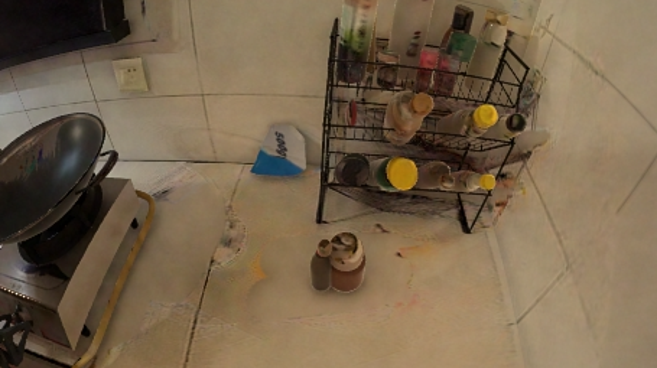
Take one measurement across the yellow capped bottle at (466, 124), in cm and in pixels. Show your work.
Actual span: about 5.2 cm
Edge pixels: (463, 109), (470, 138)
Apparent span = sqrt((470 - 463)^2 + (138 - 109)^2) = 30 px
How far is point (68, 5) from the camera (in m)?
0.408
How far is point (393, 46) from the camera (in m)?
0.568
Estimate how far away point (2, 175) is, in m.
0.440
